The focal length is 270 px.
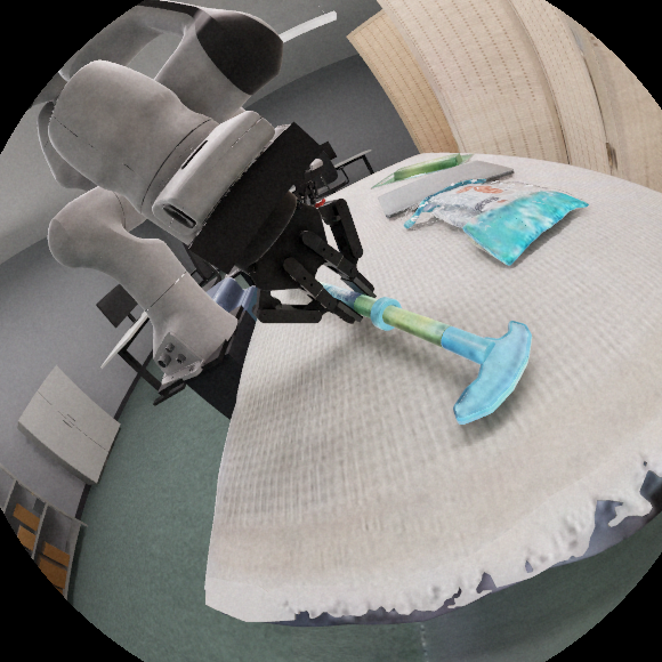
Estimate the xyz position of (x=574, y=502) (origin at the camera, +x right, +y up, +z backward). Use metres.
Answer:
(0.125, -0.090, -0.075)

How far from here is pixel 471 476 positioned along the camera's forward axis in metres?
0.12

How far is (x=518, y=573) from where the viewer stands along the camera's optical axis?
6.7cm

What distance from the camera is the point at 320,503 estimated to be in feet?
0.53

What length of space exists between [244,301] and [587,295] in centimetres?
76.2

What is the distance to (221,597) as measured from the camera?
121 mm

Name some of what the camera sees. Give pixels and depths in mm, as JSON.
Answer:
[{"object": "green package", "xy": [416, 169], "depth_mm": 703}]

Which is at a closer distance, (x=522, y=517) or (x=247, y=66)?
(x=522, y=517)

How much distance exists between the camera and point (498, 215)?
0.785 ft

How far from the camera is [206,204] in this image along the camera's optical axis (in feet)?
0.34

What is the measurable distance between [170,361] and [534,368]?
542mm

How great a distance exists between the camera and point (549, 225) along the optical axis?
21.6 centimetres

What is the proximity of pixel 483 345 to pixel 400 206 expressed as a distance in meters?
0.44

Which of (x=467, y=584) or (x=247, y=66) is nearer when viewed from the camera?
(x=467, y=584)

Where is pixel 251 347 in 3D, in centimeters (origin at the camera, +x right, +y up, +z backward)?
(-12.0, -2.5, -39.2)

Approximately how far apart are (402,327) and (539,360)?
4.36 inches

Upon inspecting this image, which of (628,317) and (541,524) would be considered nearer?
(541,524)

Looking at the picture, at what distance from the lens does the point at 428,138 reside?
4.457 ft
